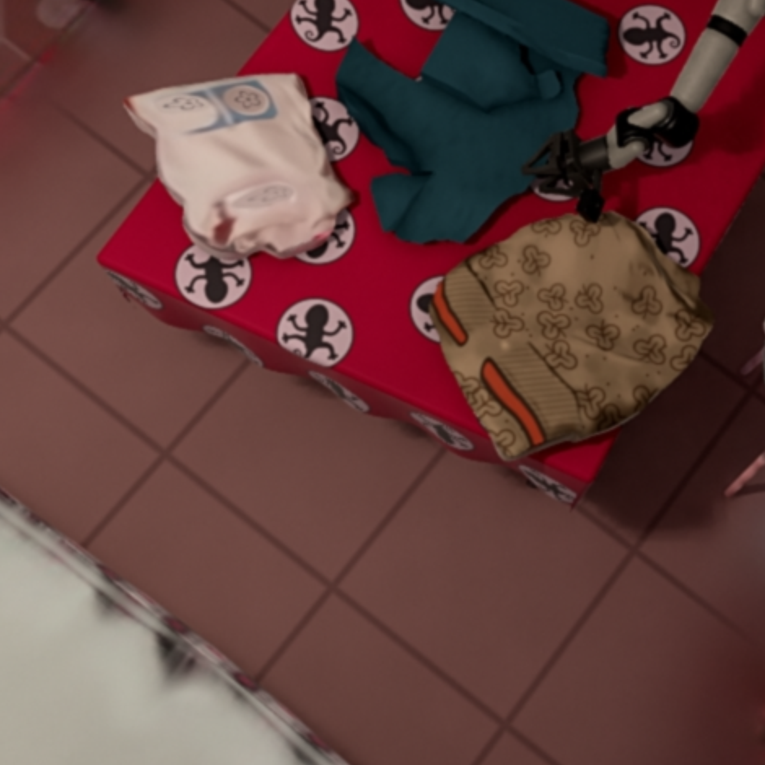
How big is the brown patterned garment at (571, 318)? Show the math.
Actual span ≈ 35.5 cm
Edge pixels: (523, 228), (626, 421)
Apparent span = √((626 - 523)² + (421 - 228)²) = 219 px
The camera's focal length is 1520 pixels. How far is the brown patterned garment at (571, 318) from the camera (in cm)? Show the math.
Distance from the camera = focal length × actual span / apparent span = 1520 × 35.5 / 219 = 246.4 cm
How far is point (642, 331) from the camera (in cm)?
240.2
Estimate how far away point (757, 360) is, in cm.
289.2
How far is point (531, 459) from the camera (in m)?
2.359
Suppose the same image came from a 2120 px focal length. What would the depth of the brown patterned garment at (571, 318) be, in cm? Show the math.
Distance from the camera = focal length × actual span / apparent span = 2120 × 35.5 / 219 = 343.7 cm
